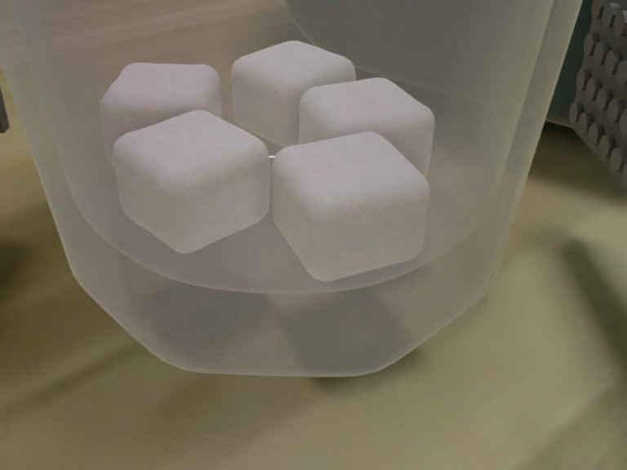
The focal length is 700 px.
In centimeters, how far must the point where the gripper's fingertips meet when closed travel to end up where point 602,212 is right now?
6.5

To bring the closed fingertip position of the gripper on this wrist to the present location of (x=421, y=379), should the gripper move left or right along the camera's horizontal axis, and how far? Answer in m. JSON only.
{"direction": "right", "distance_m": 0.018}

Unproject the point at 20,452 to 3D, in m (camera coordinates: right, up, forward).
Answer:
(-0.034, -0.025, 0.083)

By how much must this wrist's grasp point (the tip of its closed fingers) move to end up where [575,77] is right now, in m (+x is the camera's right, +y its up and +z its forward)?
(0.054, -0.003, 0.021)

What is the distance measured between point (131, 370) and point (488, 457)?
0.154 ft

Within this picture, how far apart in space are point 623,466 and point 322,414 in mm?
36

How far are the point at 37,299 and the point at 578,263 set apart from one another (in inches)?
3.34

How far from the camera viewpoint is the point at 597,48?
0.097m

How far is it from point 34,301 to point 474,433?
66 millimetres

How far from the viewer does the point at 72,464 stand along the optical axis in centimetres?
8.1

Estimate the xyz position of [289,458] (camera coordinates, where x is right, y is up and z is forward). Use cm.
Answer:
(-0.3, -2.6, 8.2)

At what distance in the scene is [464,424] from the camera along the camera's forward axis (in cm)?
8.7

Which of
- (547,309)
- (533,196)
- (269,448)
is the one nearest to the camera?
(269,448)

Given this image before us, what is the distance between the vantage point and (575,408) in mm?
89

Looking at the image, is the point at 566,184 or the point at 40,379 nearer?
the point at 40,379

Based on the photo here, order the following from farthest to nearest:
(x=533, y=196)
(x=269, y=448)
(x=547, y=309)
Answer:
(x=533, y=196)
(x=547, y=309)
(x=269, y=448)

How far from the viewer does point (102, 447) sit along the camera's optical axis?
0.083m

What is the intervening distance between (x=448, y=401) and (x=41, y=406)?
5.1cm

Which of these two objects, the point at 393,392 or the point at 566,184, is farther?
the point at 566,184

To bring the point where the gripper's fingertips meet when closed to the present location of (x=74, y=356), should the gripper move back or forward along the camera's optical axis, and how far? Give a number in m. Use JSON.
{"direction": "back", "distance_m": 0.019}

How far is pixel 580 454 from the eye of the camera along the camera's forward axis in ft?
0.273

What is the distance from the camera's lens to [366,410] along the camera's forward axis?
8.8 cm

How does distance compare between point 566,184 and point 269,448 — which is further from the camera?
point 566,184

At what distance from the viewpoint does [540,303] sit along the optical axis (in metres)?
0.106

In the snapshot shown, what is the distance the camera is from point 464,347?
0.098 m

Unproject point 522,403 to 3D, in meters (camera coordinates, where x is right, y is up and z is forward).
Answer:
(0.027, -0.021, 0.090)
